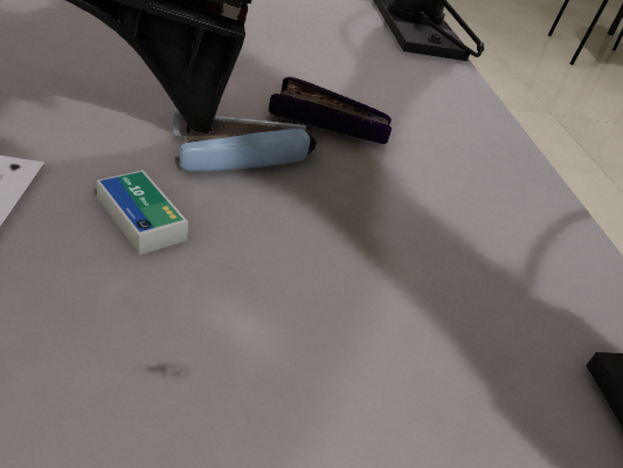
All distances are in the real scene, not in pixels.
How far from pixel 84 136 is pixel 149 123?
0.150 ft

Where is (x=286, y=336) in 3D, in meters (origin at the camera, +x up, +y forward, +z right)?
(-0.048, 0.272, -0.012)

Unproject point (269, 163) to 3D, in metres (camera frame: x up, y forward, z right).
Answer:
(0.047, 0.382, -0.028)

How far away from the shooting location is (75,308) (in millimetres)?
261

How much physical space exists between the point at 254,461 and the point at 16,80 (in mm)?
333

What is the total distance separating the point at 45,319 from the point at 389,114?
32.8 centimetres

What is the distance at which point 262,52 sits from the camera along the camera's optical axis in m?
0.540

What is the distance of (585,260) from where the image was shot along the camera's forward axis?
37.1 centimetres

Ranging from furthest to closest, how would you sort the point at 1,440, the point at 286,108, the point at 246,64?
the point at 246,64 > the point at 286,108 > the point at 1,440

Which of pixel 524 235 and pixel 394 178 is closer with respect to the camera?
pixel 524 235

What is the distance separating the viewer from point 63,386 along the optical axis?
229 millimetres

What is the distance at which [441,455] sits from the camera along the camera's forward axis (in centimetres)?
23.8

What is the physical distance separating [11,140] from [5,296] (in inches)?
5.31

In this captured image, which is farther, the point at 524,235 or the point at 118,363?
the point at 524,235

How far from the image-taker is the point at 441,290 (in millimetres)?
320

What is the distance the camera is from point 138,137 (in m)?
0.384

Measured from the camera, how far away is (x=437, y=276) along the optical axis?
0.329 metres
